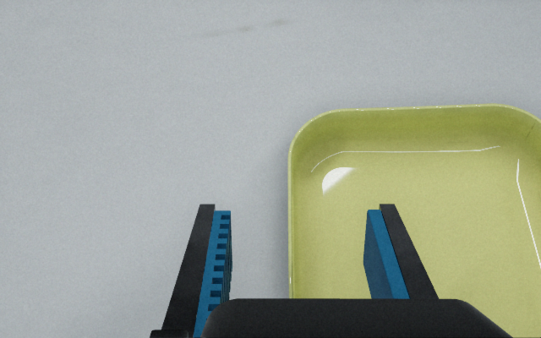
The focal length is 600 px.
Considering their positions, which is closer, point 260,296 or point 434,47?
point 260,296

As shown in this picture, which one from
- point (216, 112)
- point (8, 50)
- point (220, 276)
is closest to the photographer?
point (220, 276)

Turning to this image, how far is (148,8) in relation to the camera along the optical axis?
0.821 feet

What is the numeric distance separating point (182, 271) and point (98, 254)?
0.09 metres

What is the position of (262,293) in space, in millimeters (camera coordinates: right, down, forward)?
(-2, 39, 186)

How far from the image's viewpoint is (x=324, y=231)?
0.19 metres

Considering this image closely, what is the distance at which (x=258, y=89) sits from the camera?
0.741 feet

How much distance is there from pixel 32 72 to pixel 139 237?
88mm

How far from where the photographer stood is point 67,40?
244mm

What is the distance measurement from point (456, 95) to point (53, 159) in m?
0.15

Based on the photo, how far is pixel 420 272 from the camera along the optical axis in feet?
0.39

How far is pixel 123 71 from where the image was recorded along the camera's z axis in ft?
0.77

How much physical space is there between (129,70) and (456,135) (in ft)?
0.41

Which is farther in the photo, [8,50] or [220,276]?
[8,50]

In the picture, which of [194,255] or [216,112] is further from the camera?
[216,112]

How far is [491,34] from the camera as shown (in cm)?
23.3

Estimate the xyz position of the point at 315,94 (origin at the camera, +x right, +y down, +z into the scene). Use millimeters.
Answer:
(17, -28, 223)

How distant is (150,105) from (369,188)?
0.09 metres

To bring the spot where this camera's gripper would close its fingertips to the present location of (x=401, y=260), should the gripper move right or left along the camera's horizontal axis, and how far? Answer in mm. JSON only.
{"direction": "right", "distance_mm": 20}

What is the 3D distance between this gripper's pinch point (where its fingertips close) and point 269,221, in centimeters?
5.3

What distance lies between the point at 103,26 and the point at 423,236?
6.01 inches

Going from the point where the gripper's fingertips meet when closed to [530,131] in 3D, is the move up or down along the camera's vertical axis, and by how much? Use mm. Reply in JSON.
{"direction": "up", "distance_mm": 28}

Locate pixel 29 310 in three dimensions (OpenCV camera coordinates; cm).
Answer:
(-7.5, 4.4, 18.7)

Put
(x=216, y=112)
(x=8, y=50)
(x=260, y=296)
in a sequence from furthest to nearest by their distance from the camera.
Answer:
(x=8, y=50)
(x=216, y=112)
(x=260, y=296)

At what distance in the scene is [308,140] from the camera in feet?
0.65

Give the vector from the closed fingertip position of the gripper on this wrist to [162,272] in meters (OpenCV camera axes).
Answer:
(-0.041, 0.017, 0.046)

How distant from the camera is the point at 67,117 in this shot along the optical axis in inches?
8.84
